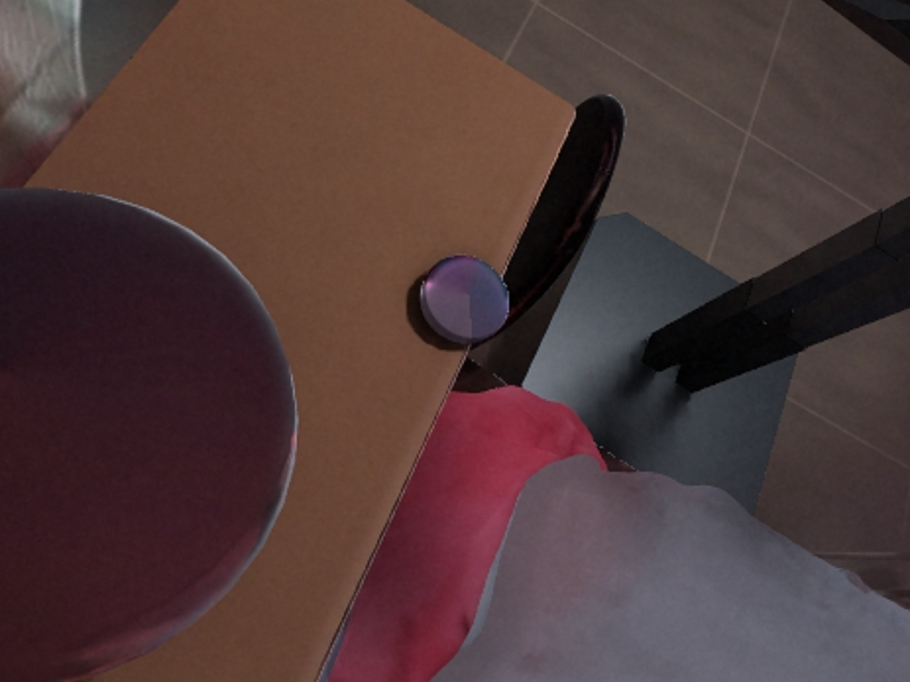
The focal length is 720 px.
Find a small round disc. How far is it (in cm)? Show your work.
Position in the image: (476, 287)
Edge pixels: (464, 255), (464, 343)
Size in pixels = 343 - 255 = 88 px
Physical size ≈ 5.5 cm
Depth = focal length * physical size / size in pixels = 720 * 5.5 / 88 = 45.0 cm
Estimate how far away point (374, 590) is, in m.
0.83
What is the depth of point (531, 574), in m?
0.88
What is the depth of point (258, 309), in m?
0.29
